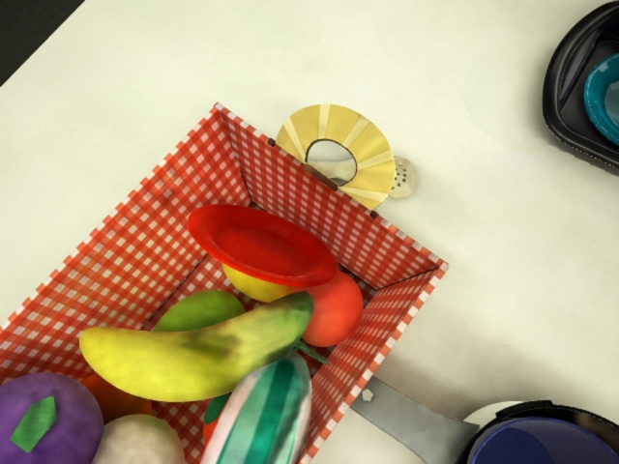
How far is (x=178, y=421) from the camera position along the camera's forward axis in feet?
1.04

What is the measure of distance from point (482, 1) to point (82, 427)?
1.540 feet

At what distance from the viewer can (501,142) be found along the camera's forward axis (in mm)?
366

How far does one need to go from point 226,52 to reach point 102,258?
241 mm

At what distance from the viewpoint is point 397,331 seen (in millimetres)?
231

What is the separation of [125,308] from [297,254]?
13.2cm

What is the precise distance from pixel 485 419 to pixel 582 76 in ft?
1.01

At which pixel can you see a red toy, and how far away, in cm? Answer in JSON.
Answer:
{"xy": [297, 255], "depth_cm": 30.3}

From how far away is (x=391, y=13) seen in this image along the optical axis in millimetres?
413

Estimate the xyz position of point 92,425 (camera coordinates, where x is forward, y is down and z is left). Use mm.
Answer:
(236, 107, 120)

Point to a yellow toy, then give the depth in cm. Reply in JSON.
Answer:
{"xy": [110, 352], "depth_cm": 24.7}

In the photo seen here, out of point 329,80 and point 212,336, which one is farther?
point 329,80

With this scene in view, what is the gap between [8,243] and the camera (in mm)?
371

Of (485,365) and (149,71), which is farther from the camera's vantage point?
(149,71)

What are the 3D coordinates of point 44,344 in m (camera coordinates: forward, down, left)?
(0.273, 0.072, 0.169)

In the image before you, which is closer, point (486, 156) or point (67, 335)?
point (67, 335)

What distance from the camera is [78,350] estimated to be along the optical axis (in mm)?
298

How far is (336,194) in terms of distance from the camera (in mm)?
260

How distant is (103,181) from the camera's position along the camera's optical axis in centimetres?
38.2
